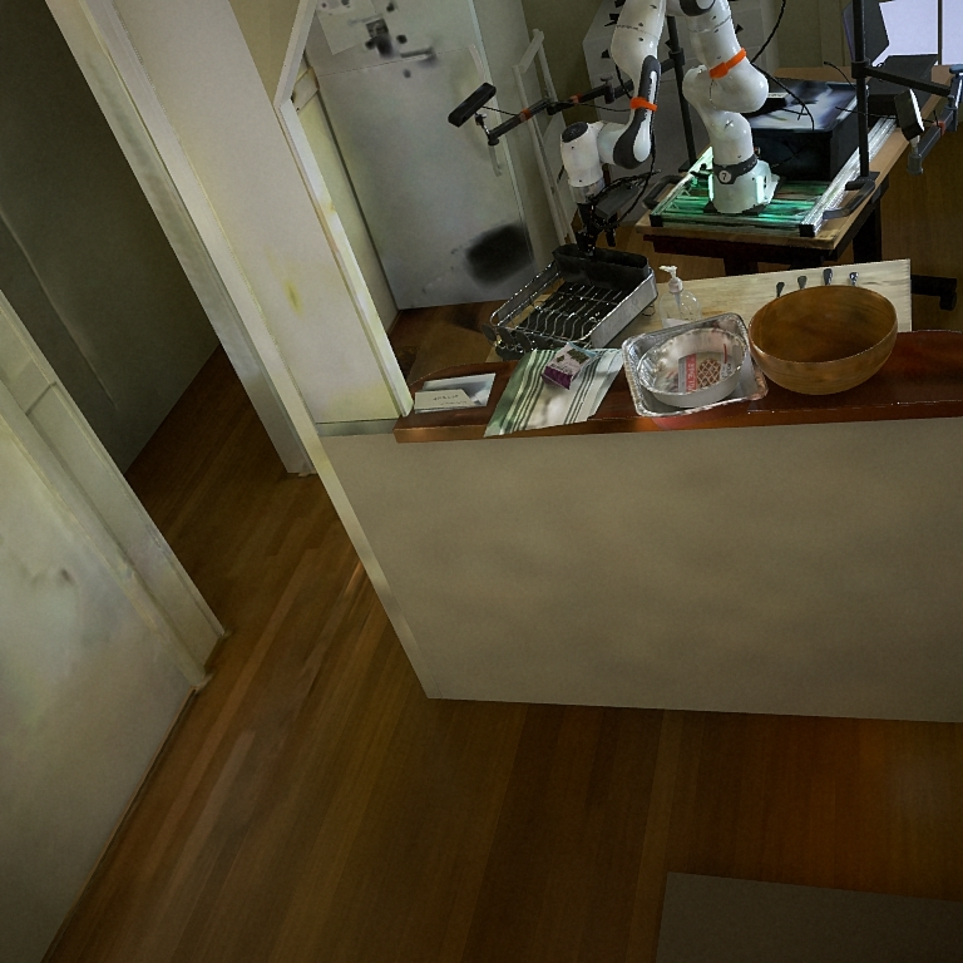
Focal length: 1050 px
Edge to edge, the wooden bowl at (834, 344) spans about 0.28m.
Looking at the dark grey utensil holder at (613, 267) and the wooden bowl at (834, 344), the camera sits closer to the wooden bowl.
